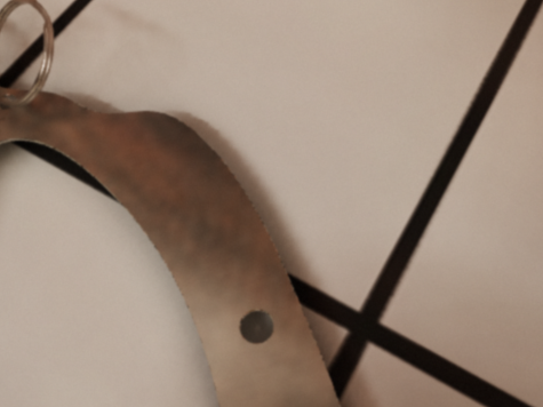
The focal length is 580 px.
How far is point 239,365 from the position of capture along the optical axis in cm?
10.2

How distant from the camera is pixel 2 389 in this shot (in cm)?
10.9

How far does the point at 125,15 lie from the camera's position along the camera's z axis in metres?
0.145

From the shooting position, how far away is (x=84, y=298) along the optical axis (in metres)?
0.115

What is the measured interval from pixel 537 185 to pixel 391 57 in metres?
0.044

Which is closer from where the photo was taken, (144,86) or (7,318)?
(7,318)

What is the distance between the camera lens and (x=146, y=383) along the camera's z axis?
107mm

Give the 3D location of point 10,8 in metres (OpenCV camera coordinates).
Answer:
(-0.057, -0.043, 0.129)

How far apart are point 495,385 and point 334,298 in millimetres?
33

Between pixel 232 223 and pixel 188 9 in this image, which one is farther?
pixel 188 9

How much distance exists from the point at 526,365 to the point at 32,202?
10.3cm

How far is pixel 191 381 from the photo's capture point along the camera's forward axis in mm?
107

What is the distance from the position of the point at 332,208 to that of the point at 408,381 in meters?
0.037

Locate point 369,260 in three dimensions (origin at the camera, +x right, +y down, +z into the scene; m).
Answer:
(0.019, 0.011, 0.114)

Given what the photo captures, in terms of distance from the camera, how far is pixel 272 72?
5.30 inches

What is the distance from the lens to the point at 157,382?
0.107 metres

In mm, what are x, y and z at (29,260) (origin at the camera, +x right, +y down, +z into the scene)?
(-48, 11, 120)

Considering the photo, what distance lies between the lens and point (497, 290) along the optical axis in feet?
0.357

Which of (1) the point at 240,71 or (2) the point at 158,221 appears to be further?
(1) the point at 240,71

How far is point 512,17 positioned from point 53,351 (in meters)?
0.126

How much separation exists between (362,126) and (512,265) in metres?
0.043
